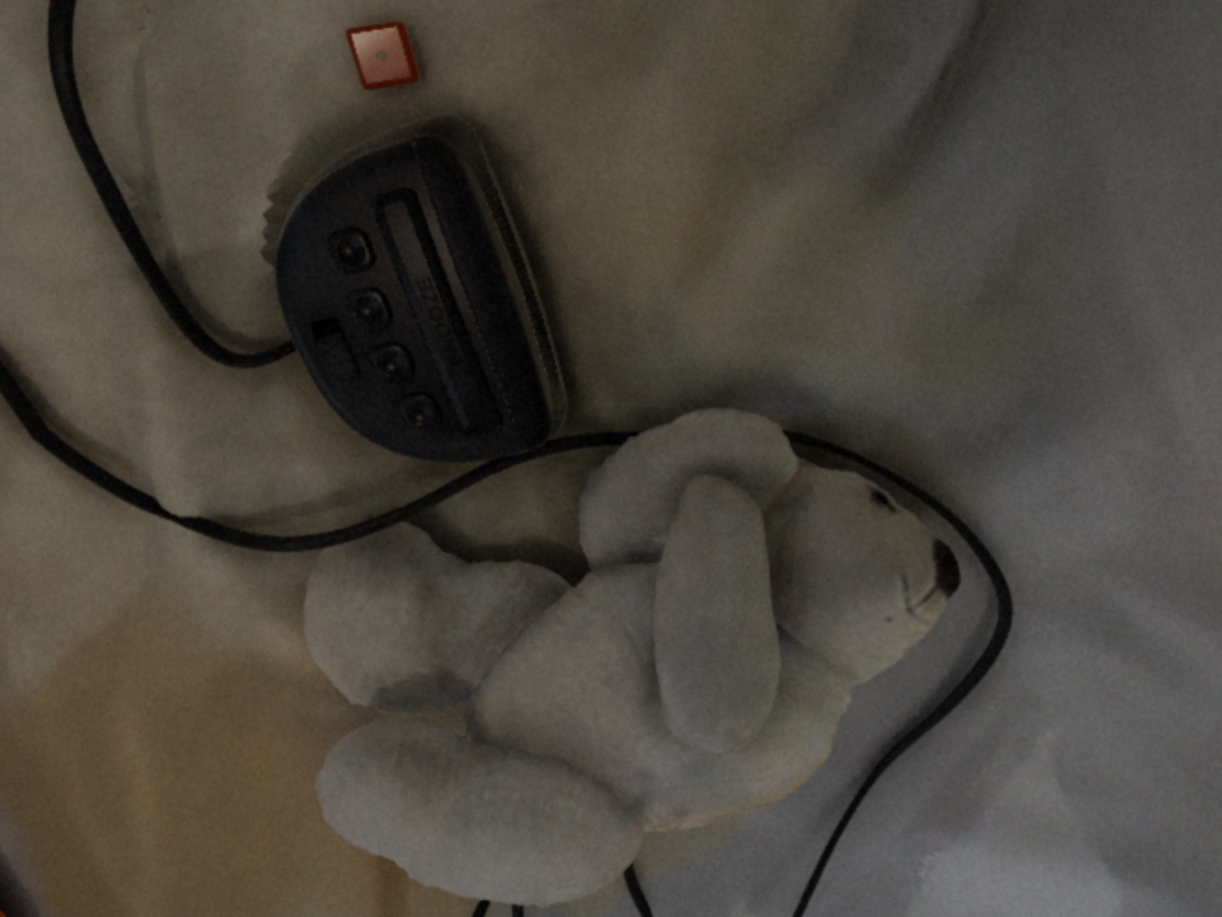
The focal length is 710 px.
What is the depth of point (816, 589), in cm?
19.5
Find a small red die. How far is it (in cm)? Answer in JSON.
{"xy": [373, 60], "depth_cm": 19.3}
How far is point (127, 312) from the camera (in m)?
0.210
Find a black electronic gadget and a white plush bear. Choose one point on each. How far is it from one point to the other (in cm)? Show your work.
Black electronic gadget: at (332, 274), depth ≈ 18.7 cm
White plush bear: at (598, 688), depth ≈ 19.8 cm
Difference in the image plane ≈ 13.3 cm
Depth difference = 19.8 - 18.7 = 1.1 cm
Distance = √(difference in the image plane² + depth difference²) = √(13.3² + 1.1²) = 13.3 cm
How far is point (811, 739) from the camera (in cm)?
20.0
